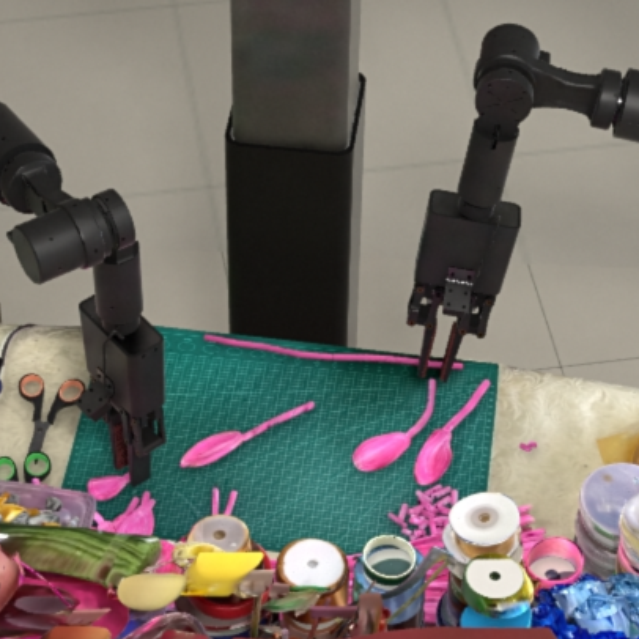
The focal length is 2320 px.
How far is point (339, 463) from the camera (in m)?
2.498
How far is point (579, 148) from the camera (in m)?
3.942
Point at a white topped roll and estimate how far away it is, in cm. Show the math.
Pixel: (334, 573)
Edge pixels: (280, 553), (344, 578)
Span in the image = √((344 − 280)² + (578 − 553)²) = 69 px
Real span ≈ 6.8 cm
Depth = focal length × real span / span in the image = 2320 × 6.8 / 69 = 228.6 cm
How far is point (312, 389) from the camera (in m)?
2.571
